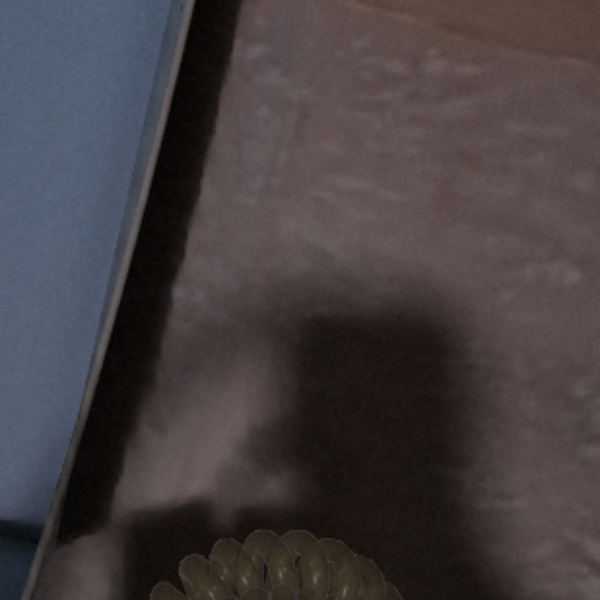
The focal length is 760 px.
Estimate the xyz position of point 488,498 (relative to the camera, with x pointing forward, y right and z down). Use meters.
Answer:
(0.146, 0.032, 0.034)

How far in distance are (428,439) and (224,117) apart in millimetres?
71

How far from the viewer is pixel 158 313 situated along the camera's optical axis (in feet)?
0.473

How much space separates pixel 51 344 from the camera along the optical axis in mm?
140

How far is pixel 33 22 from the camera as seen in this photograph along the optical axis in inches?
5.54

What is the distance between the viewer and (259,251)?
145 millimetres

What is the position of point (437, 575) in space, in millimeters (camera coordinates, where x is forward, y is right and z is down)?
(145, 23, 47)

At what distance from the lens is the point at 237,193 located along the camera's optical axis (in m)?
0.146

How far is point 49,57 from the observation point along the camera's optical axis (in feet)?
0.462

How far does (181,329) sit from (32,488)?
0.128 feet

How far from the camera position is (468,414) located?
0.147 meters

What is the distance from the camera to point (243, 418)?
14.5 centimetres
